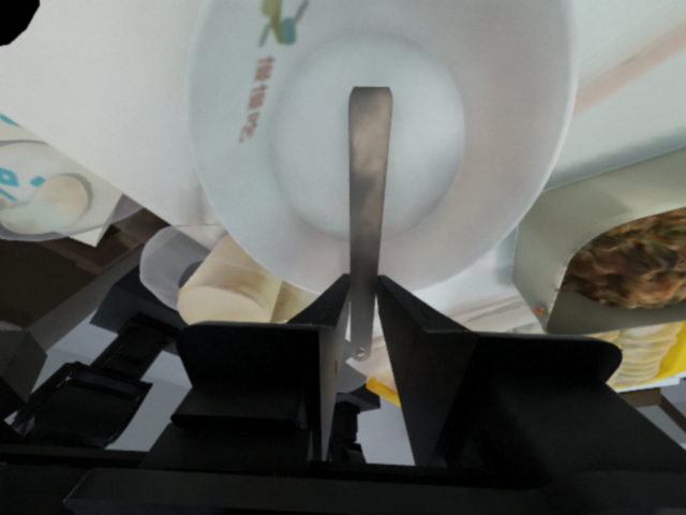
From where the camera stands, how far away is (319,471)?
0.039 m

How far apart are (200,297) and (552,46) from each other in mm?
212

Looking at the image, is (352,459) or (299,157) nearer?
(299,157)

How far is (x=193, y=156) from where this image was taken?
0.262ft

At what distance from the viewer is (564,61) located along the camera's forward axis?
6.1 cm

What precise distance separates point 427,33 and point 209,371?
0.133m

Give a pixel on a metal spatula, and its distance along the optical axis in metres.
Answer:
(370, 132), 0.097 metres

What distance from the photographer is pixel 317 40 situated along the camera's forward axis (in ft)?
0.270

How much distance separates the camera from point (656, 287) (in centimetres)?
15.4

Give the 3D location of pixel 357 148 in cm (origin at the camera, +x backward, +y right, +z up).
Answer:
(-9.9, 0.7, 5.4)

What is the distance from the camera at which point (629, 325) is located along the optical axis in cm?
16.7

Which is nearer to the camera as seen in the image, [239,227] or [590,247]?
[239,227]

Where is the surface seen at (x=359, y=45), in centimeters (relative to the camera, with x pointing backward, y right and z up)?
(-8.5, 0.7, 9.0)

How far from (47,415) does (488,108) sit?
399mm

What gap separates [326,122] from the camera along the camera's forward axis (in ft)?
0.338

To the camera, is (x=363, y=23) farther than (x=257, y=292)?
No

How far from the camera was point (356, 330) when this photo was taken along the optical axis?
11.8 cm

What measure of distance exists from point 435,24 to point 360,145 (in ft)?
0.154
